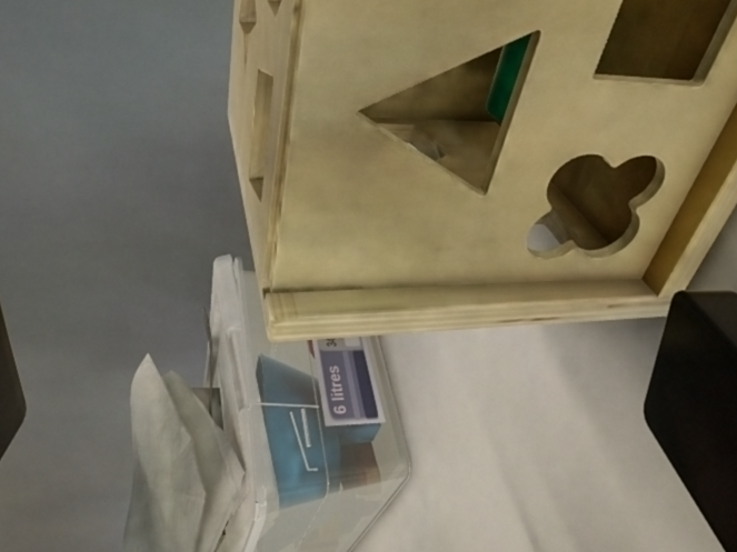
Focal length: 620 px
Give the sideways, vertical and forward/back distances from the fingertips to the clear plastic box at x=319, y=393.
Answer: Should be 0.009 meters to the left, 0.266 meters down and 0.275 meters forward.
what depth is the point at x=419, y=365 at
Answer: Somewhere near 0.426 meters.
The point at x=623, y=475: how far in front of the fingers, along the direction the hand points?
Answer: Approximately 0.093 meters.
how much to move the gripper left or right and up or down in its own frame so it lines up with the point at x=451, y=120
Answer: The sideways and vertical offset from the gripper's axis to the point at x=451, y=120 is 0.058 meters to the right and 0.037 meters down.
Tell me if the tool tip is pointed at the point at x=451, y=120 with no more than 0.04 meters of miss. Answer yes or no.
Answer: No
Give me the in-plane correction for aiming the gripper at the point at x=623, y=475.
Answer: Move 0.111 meters to the right and 0.142 meters down.
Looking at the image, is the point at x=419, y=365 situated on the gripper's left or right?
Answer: That's right.
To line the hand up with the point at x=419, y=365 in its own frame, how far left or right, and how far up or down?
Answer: Aligning the claw with the point at x=419, y=365 in the tool frame takes 0.061 meters to the right and 0.229 meters down.
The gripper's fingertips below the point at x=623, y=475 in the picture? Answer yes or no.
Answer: No.
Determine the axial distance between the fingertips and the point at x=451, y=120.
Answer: Close to 0.209 meters.
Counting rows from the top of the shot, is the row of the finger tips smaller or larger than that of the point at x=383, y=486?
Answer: The row number is smaller for the finger tips.
